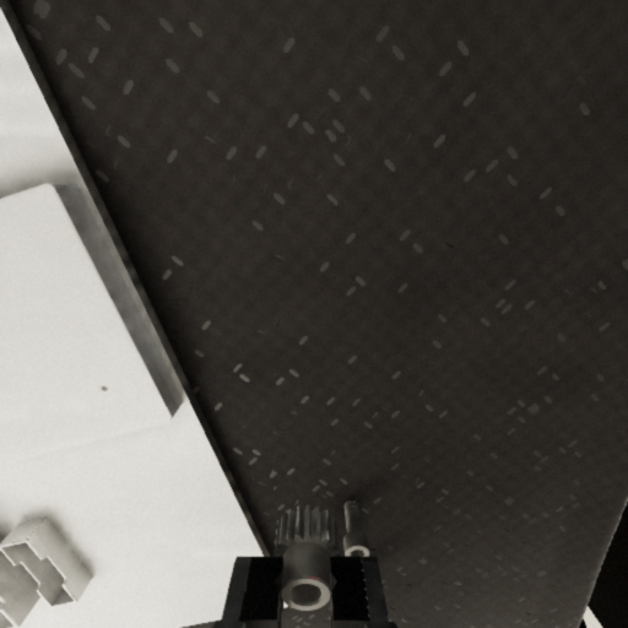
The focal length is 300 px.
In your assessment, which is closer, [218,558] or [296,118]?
[296,118]

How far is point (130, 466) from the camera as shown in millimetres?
165

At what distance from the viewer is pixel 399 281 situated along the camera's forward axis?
0.464 feet

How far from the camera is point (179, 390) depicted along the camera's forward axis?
0.492ft

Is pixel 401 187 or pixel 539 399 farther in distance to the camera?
pixel 539 399

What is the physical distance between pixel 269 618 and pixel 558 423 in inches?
6.76

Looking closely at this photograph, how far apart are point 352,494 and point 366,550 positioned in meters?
0.030

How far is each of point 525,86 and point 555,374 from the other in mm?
133

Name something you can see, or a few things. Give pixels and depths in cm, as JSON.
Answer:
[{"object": "grey socket head screw", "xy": [353, 526], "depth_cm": 16.7}, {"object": "small grey gear", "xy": [312, 556], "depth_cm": 9.5}]

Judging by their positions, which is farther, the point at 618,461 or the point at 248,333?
the point at 618,461

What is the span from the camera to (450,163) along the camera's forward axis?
0.412 feet

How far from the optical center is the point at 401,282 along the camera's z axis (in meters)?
0.142

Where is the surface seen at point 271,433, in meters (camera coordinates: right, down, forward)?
(-0.023, 0.066, 0.168)

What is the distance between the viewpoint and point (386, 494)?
0.601 feet

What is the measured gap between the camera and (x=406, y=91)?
0.385 feet

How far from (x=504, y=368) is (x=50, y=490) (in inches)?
10.04

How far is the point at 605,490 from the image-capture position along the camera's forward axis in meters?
0.180

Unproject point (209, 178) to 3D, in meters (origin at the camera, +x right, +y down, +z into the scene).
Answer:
(-0.043, -0.056, 0.126)
